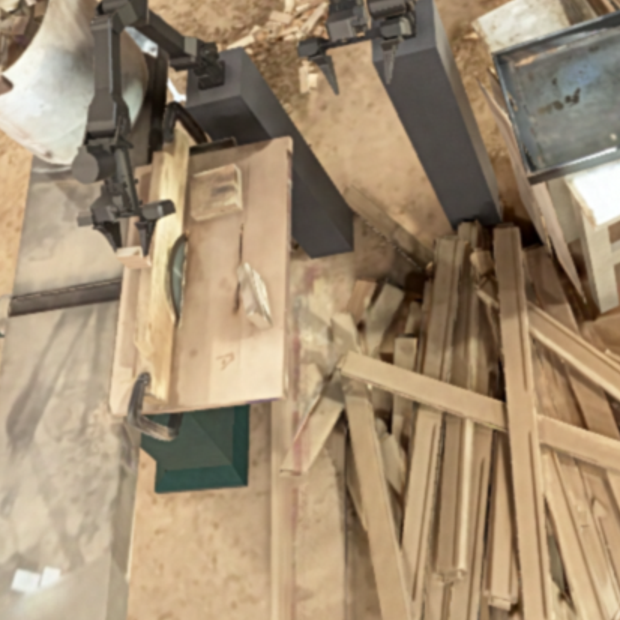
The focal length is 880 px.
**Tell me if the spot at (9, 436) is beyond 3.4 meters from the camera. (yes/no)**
no

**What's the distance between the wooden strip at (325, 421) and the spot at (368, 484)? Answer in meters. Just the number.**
0.27

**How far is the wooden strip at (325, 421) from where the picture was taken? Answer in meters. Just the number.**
2.43

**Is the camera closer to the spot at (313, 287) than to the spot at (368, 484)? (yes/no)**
no

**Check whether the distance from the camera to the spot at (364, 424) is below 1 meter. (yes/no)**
no

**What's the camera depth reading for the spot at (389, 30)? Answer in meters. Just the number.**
1.42

